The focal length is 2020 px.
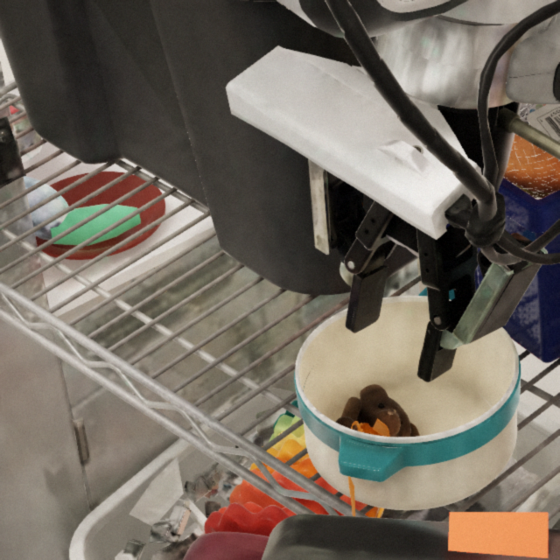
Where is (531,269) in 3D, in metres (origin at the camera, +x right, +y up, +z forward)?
(0.127, 0.005, 1.024)

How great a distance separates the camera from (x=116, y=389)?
125.4cm

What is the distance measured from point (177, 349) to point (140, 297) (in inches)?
3.08

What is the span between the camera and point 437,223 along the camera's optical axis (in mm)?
915

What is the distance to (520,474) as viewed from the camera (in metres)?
1.807

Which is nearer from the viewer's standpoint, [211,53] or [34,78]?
[211,53]

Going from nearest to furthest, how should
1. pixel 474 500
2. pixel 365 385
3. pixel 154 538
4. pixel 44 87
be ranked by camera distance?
pixel 474 500
pixel 365 385
pixel 44 87
pixel 154 538

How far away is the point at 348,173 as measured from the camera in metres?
0.941

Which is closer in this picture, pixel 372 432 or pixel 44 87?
pixel 372 432

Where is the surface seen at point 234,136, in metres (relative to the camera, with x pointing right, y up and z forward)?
(-0.027, 0.086, 1.215)

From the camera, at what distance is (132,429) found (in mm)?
1819

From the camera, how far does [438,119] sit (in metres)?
0.955

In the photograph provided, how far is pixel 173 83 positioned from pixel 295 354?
0.699 m

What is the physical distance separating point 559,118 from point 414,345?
176 millimetres

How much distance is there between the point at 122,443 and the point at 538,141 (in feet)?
2.977

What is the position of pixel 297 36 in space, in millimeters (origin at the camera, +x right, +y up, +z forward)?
(10, 136, 1131)

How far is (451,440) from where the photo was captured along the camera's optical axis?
107.5 cm

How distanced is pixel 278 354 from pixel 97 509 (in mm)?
230

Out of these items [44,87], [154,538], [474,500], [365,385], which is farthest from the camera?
[154,538]

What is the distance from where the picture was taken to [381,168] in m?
0.927

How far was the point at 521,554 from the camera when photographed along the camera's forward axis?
59.2 centimetres

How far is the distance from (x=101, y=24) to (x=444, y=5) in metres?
0.475

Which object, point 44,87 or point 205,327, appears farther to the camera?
point 205,327
